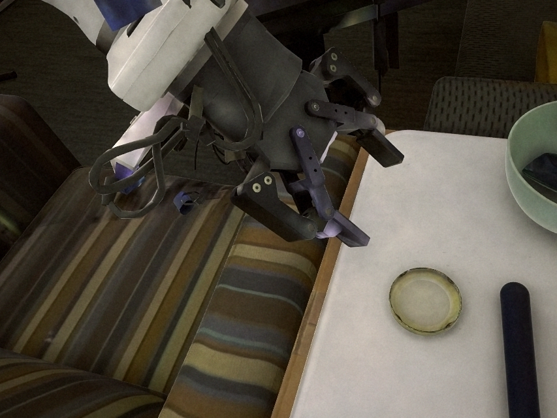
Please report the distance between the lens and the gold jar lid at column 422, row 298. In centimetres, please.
40.1 centimetres
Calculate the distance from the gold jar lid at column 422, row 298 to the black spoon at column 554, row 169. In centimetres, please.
20.3 centimetres
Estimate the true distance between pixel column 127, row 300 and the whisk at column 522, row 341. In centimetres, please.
62.7 centimetres
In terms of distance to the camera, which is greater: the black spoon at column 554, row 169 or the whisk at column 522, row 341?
The black spoon
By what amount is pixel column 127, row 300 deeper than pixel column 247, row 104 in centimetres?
53.0 centimetres
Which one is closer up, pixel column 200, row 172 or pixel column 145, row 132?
Pixel column 145, row 132
